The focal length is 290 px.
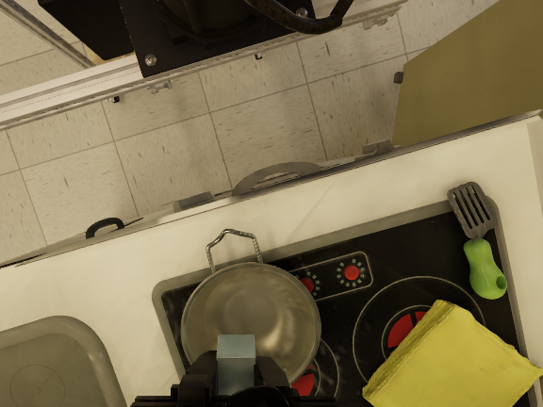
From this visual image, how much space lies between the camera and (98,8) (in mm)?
540

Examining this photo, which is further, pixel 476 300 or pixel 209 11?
pixel 476 300

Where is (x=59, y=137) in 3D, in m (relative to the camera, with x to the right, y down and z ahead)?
(-0.646, -0.203, 0.821)

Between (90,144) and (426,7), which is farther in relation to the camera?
(426,7)

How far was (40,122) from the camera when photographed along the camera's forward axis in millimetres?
810

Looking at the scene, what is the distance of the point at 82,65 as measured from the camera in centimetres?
66.2

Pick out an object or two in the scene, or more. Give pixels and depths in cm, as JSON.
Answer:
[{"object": "light blue gray cube", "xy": [235, 371], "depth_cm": 16.9}, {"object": "spatula", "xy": [493, 288], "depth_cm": 23.1}]

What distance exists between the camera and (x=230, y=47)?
222mm

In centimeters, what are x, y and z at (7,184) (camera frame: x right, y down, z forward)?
(-81.7, -6.0, 81.4)

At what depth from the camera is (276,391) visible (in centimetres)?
13.2

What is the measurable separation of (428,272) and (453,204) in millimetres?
57

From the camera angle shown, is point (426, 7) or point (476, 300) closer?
point (476, 300)

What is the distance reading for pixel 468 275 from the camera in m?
0.25

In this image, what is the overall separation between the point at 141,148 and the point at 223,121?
0.866 ft

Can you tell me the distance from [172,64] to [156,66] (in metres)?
0.01

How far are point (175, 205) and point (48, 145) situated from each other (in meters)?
0.83

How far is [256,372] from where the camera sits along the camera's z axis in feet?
0.51

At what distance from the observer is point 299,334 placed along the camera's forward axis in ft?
0.74
